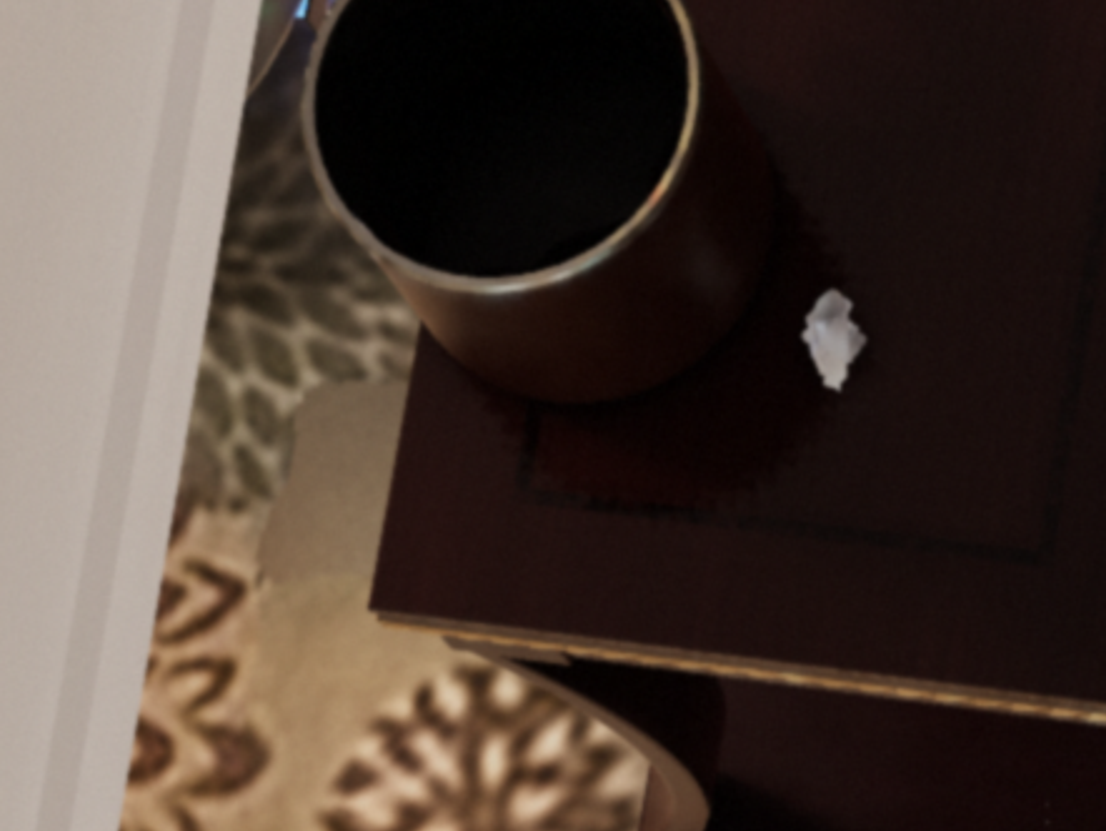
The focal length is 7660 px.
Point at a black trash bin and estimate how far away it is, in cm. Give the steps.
Location: (521, 186)
Opposite edges: (390, 278), (695, 26)
Span in the image = sqrt((695 - 390)**2 + (278 - 26)**2) = 396 px
Real span ~ 21.8 cm
Depth = focal length * real span / span in the image = 7660 * 21.8 / 396 = 421.7 cm
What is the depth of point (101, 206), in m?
2.585
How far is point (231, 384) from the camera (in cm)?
534.4
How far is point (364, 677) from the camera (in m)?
5.254
